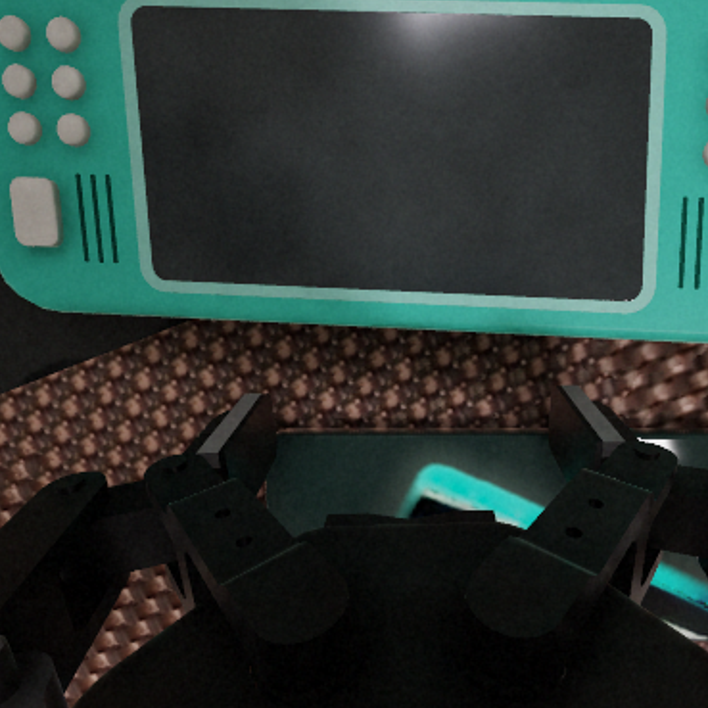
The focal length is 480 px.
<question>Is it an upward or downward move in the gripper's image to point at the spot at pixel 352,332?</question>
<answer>To point straight at the spot at pixel 352,332, the robot's hand shifts in its camera picture up.</answer>
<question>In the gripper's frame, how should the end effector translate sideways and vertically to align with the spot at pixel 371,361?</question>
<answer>The alignment correction needed for the spot at pixel 371,361 in the gripper's frame is 0.5 inches left and 0.5 inches up.</answer>
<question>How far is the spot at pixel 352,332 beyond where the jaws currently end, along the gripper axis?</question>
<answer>The along-axis distance from the fingertips to the spot at pixel 352,332 works out to 0.5 inches.</answer>
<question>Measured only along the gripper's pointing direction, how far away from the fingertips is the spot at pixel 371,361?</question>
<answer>The fingertips would draw level with the spot at pixel 371,361 after a forward move of 0.4 inches.</answer>
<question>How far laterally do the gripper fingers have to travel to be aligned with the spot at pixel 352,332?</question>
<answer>The lateral shift required before the jaws line up with the spot at pixel 352,332 is 0.8 inches left.</answer>
